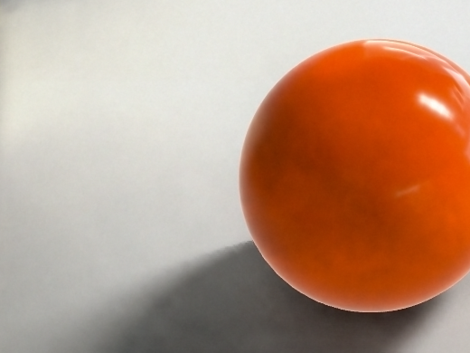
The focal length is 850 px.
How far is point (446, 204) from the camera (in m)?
0.140
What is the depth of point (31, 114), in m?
0.270
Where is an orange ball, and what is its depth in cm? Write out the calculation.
Pixel: (374, 136)
Endpoints: (375, 39), (375, 312)
Size in the image = 312 - 39 = 273 px
Real size ≈ 4.9 cm
Distance = focal length · real size / size in the image = 850 · 4.9 / 273 = 15.3 cm
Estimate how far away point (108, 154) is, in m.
0.239
